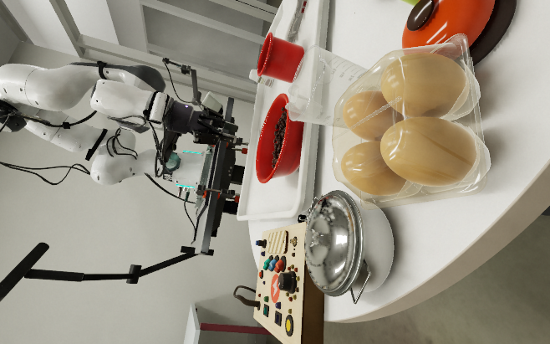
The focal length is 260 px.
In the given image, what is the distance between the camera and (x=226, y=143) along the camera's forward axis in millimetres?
971

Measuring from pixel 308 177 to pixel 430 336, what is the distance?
3.139ft

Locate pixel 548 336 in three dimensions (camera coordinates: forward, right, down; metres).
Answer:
(0.690, 0.675, 0.405)

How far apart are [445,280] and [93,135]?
107.4cm

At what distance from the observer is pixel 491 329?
0.804 m

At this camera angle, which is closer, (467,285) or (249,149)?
(249,149)

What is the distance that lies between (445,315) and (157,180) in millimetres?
2274

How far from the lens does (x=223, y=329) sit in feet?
5.288

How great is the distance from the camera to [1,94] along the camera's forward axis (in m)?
0.665

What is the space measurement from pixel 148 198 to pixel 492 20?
254.8 cm

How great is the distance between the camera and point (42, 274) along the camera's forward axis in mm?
679

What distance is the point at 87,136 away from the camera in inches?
34.97

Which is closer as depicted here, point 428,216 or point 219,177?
point 428,216

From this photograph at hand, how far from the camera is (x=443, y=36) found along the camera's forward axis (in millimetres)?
184

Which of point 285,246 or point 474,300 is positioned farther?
point 474,300

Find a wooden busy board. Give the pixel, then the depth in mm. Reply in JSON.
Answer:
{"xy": [292, 311], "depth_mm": 331}

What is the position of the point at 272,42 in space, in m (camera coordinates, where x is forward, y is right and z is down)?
(0.524, -0.006, -0.264)

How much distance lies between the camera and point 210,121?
669mm
